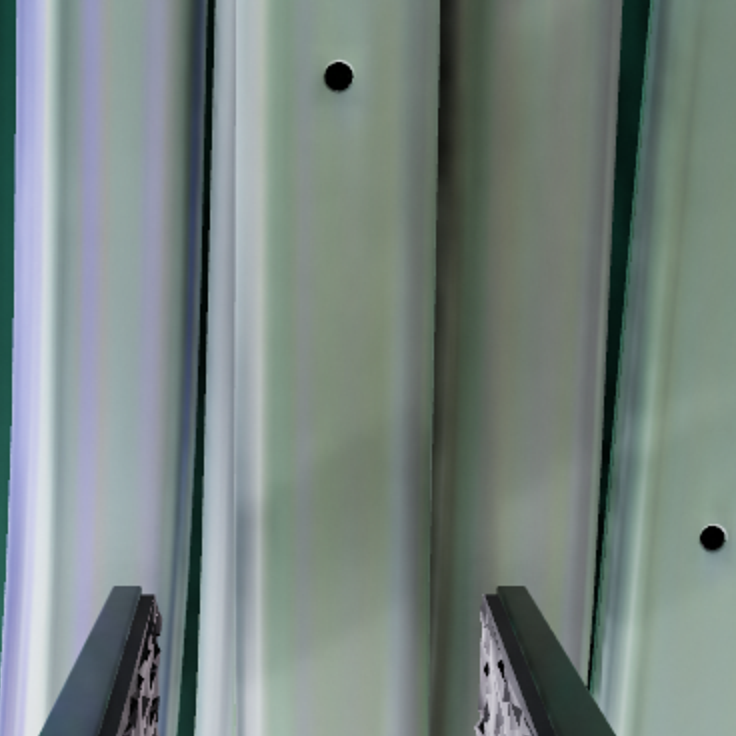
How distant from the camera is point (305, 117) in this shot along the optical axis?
186mm

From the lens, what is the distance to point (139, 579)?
0.21m

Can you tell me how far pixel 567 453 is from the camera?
213 mm

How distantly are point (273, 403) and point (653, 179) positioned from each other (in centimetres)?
6.6

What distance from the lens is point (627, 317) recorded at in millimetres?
217

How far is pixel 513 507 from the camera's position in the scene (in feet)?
0.70

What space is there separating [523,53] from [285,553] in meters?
0.08

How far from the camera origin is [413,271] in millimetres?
191

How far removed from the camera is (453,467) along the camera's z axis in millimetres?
213

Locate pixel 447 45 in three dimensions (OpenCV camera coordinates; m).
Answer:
(0.012, -0.047, 0.202)

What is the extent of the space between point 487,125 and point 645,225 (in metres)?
0.03

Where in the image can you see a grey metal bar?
(713, 381)

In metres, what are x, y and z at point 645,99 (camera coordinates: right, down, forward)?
(0.042, -0.041, 0.211)

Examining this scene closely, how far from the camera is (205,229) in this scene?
0.22m

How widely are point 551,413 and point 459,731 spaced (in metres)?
0.05
